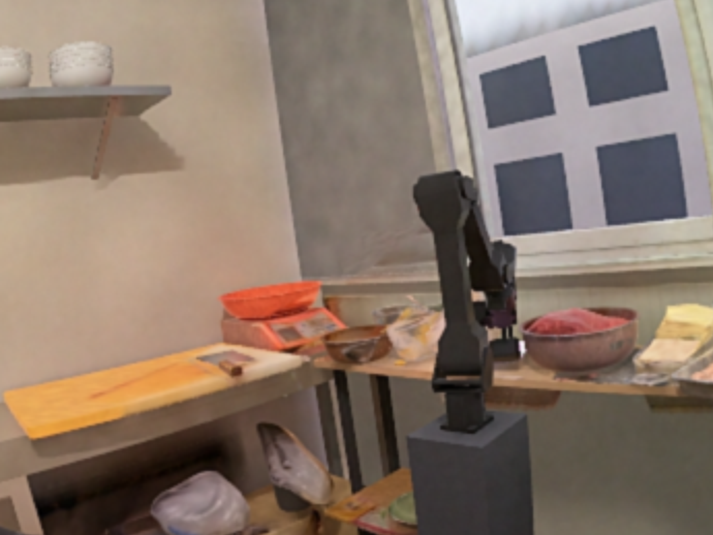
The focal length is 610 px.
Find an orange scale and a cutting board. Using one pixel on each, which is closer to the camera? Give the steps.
Orange scale: pixel (286, 312), depth ≈ 162.5 cm
Cutting board: pixel (67, 414), depth ≈ 111.0 cm
Comparison: 111.0 < 162.5
Closer to the camera: cutting board
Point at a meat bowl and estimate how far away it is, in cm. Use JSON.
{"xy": [585, 345], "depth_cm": 103.0}
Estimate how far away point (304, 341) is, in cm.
157.4
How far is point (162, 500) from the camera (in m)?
1.387
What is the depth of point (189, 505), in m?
1.357
